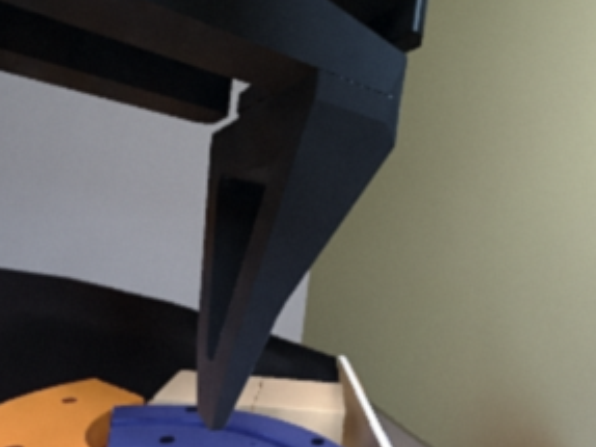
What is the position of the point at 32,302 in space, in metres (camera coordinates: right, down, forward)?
(-0.104, 0.036, 0.213)

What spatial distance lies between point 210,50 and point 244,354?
5.7 cm

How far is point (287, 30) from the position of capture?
0.081 m

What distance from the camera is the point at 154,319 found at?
215 mm

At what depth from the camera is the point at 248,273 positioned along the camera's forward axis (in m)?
0.095

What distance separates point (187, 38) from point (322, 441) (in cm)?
11.8

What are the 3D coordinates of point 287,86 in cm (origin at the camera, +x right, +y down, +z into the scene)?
(0.0, -2.5, 9.4)

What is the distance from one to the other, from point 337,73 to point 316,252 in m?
0.033

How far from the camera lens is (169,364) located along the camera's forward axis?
0.212m

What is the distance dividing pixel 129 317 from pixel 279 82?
0.155 meters

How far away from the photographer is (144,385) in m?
0.212

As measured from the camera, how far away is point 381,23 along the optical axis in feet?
0.337

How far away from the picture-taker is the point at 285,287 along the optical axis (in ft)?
0.308

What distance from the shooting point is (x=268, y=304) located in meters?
0.094

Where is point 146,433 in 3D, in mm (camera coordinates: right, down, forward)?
(-45, 66, 146)

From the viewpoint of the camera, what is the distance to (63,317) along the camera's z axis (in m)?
0.213
